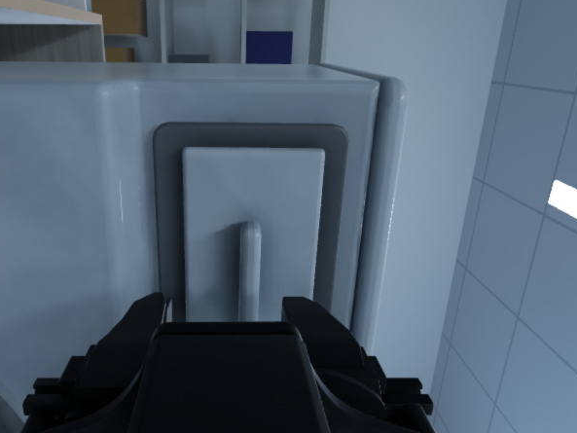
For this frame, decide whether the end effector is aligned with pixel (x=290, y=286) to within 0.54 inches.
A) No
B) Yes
A)
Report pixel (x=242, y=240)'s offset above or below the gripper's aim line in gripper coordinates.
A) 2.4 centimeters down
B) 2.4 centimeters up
B)
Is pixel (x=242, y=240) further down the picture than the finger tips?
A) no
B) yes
A)
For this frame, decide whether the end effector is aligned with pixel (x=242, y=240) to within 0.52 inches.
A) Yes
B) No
B)
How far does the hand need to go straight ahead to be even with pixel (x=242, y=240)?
0.9 centimeters
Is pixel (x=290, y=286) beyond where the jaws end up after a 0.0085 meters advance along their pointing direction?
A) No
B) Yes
B)
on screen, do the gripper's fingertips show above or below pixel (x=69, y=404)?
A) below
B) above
B)
